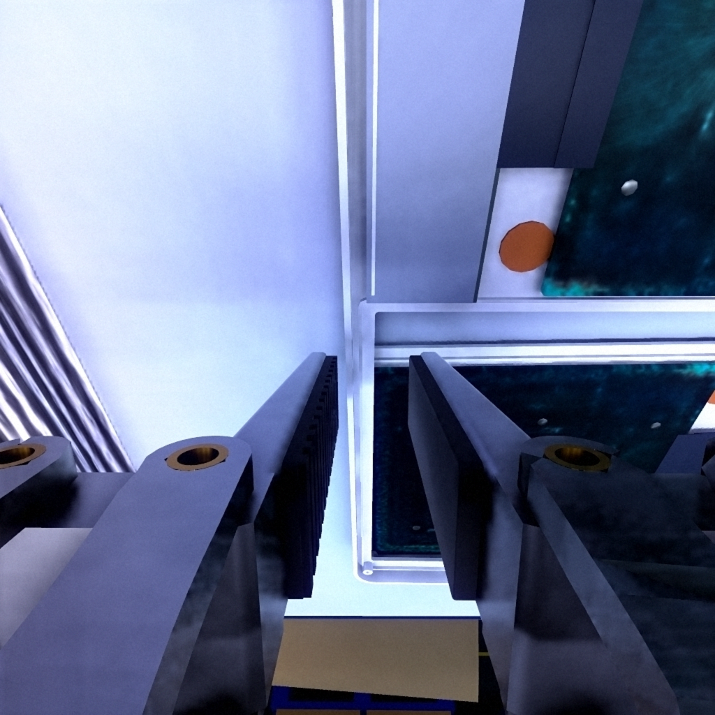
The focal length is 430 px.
**Question:** Verify: the spot at pixel (376, 89) has smaller depth from the camera than the spot at pixel (630, 517).
**Answer:** No

**Question:** Along the viewing direction, how far away is the spot at pixel (351, 253) in m? A rough figure will do. Digits only.
**Answer:** 0.11

**Question:** quick check: the spot at pixel (522, 359) or the spot at pixel (497, 244) closer to cam?
**Answer:** spot at pixel (497, 244)

**Question:** The spot at pixel (459, 375) and the spot at pixel (261, 675): which of them is farther from the lens?
**Answer:** spot at pixel (459, 375)

**Question:** Say how far the spot at pixel (459, 375) is from the spot at pixel (522, 359). (Unit: m) A rough figure will do. Digits only.
**Answer:** 0.06

**Question:** What distance is there between the spot at pixel (630, 517) and the spot at pixel (261, 675) in m? A rough figure will do. Digits only.
**Answer:** 0.04

